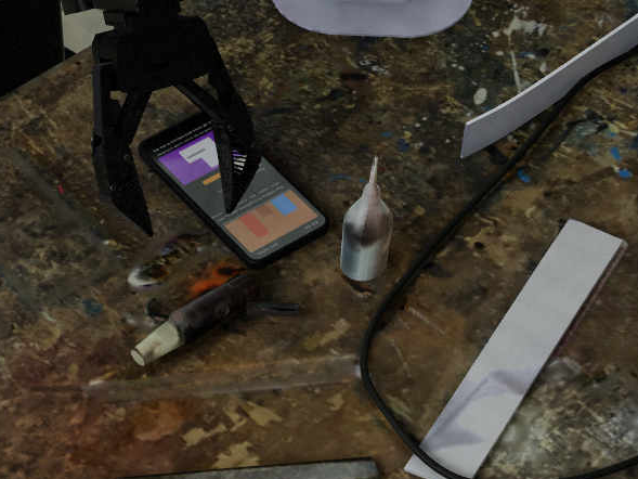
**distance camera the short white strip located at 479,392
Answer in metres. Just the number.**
2.18

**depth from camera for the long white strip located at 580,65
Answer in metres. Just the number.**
2.39

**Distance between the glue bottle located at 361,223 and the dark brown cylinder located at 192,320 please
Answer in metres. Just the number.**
0.15

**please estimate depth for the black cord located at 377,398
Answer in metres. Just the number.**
2.16

